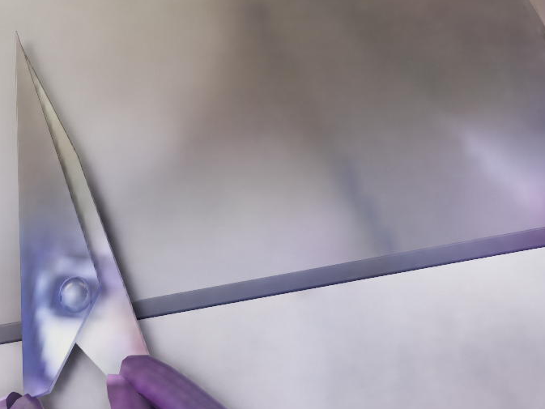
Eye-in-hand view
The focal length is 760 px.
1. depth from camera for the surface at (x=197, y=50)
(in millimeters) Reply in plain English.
The z-distance from the camera to the surface at (x=197, y=50) is 200 mm.
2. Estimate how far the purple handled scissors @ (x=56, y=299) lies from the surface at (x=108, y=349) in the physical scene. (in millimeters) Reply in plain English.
The Euclidean distance from the surface at (x=108, y=349) to the purple handled scissors @ (x=56, y=299) measures 17 mm.
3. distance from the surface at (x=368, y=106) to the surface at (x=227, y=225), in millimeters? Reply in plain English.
The estimated distance from the surface at (x=227, y=225) to the surface at (x=368, y=106) is 46 mm.
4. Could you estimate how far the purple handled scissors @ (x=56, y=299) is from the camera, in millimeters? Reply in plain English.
Relative to the camera, the purple handled scissors @ (x=56, y=299) sits at a depth of 177 mm.
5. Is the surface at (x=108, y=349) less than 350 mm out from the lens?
Yes
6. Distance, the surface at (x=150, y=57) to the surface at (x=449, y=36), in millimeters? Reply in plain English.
Taking depth into account, the surface at (x=150, y=57) and the surface at (x=449, y=36) are 77 mm apart.
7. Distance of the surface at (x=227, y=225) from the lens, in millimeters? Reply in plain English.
The camera sees the surface at (x=227, y=225) at a depth of 184 mm.
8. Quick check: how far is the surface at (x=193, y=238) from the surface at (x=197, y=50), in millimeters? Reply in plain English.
The surface at (x=197, y=50) lies at a distance from the surface at (x=193, y=238) of about 51 mm.
